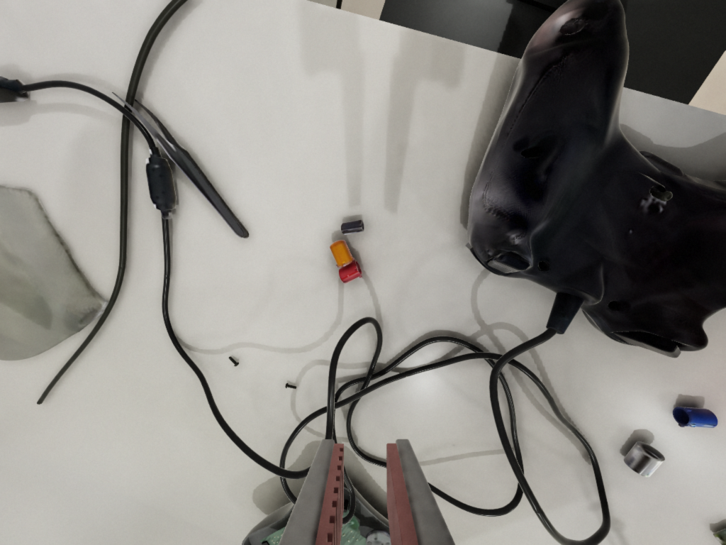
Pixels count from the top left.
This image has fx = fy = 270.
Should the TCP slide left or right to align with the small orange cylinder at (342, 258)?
left
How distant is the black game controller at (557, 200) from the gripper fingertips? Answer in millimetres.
~123 mm
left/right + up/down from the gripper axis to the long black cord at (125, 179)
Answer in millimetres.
160 mm to the left, 131 mm up
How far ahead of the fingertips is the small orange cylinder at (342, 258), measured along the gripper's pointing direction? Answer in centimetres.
~7.8 cm
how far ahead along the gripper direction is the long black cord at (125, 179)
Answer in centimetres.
~9.0 cm
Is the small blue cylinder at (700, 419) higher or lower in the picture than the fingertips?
higher
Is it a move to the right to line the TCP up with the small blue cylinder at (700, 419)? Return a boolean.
true
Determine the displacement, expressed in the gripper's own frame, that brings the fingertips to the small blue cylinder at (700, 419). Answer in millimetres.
196 mm to the right, 18 mm down, 76 mm forward
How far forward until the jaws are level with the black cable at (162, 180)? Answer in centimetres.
~7.9 cm
